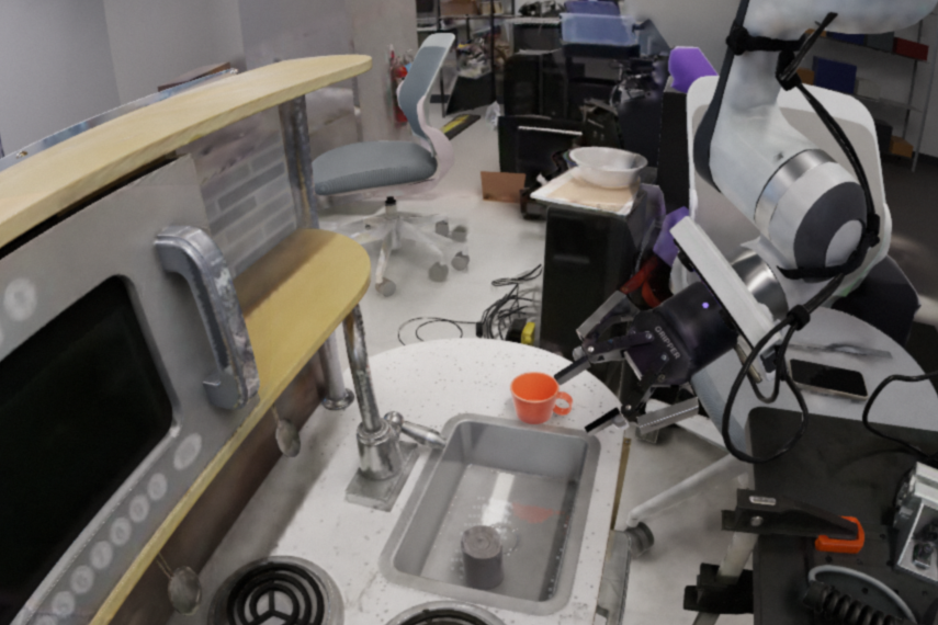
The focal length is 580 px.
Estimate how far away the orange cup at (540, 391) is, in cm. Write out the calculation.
Real size ~ 6.1 cm
Endpoints: (535, 371), (547, 419)
Size in pixels = sqrt((547 - 535)**2 + (419 - 371)**2) = 49 px
Depth = focal length * real size / size in pixels = 580 * 6.1 / 49 = 72.2 cm
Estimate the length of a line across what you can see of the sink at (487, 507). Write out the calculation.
Real size ~ 18.6 cm
Endpoints: (411, 492), (584, 528)
Size in pixels = sqrt((584 - 411)**2 + (528 - 492)**2) = 177 px
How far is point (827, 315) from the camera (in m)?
1.093
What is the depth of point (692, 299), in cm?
51.1
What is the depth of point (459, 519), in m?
0.659
